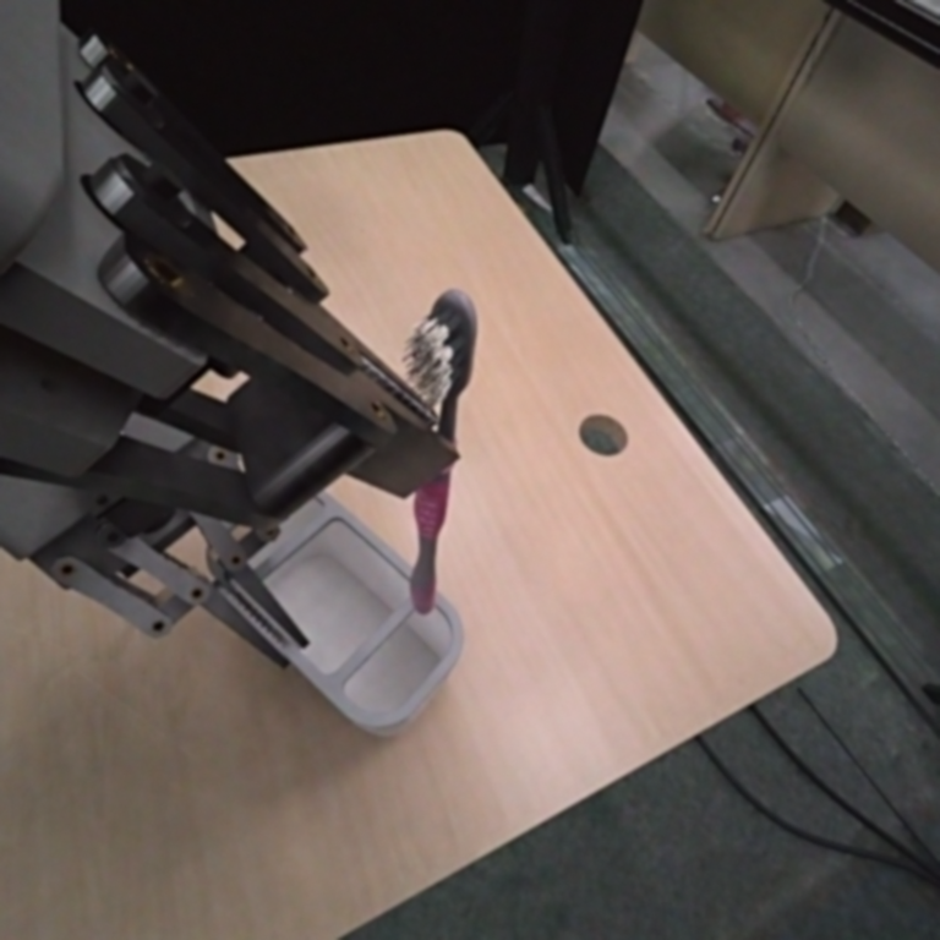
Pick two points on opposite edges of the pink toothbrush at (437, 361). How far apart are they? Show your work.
True span: about 3.5 cm
Edges: (427, 413), (453, 288)
Apparent span = sqrt((453 - 427)^2 + (413 - 288)^2) = 128 px
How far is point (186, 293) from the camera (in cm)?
6.2
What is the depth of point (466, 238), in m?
0.646
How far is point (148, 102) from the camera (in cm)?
9.0
